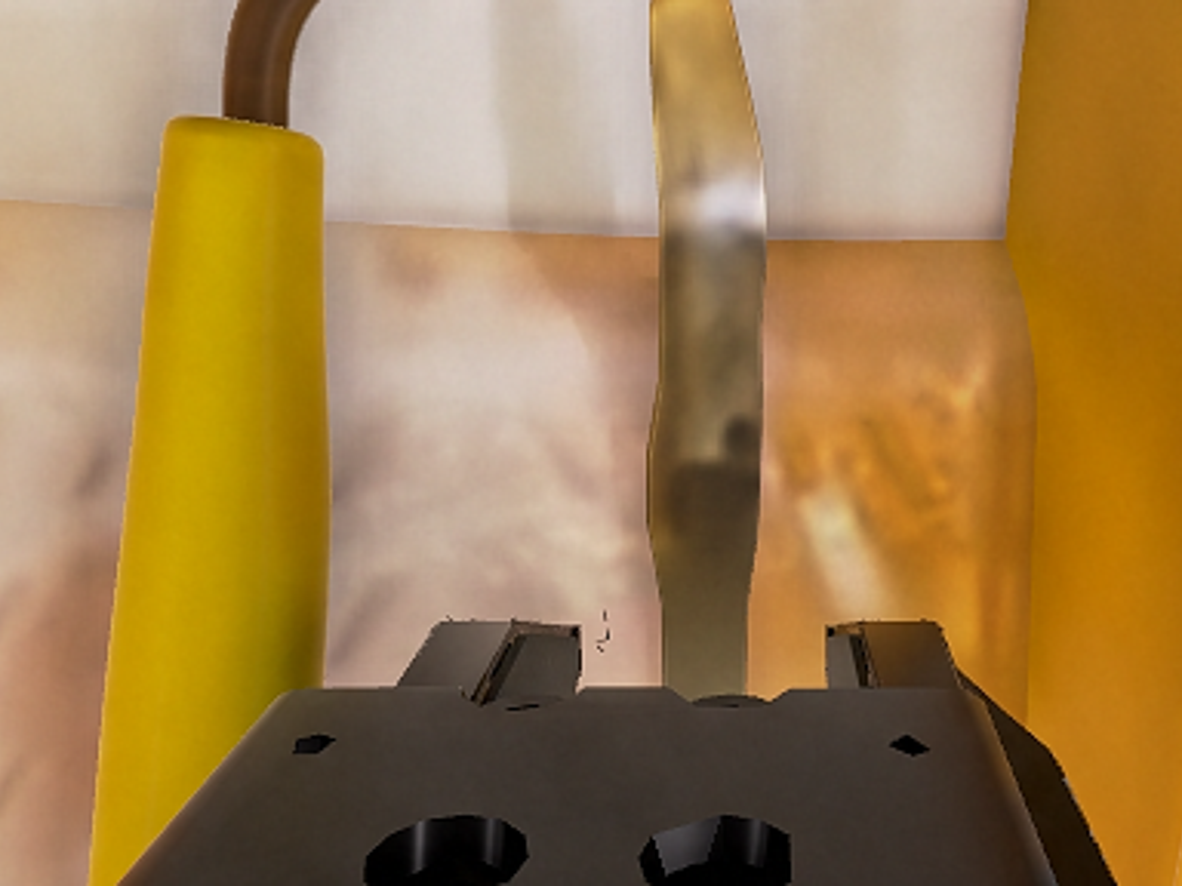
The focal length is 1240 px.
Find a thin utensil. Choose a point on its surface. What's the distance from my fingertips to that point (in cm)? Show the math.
Where the fingertips would meet: at (703, 646), depth ~ 14.2 cm
Thin utensil: at (712, 327), depth ~ 13.6 cm
Ahead = object depth - fingertip depth = 13.6 - 14.2 = -0.6 cm
Right of the fingertips ~ 0.1 cm
Down from the fingertips ~ -3.6 cm
Total distance = sqrt(ahead**2 + right**2 + down**2) = sqrt((-0.6)**2 + 0.1**2 + (-3.6)**2) = 3.7 cm
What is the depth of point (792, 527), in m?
0.148
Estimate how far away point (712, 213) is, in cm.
13.2
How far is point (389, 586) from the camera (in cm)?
14.1
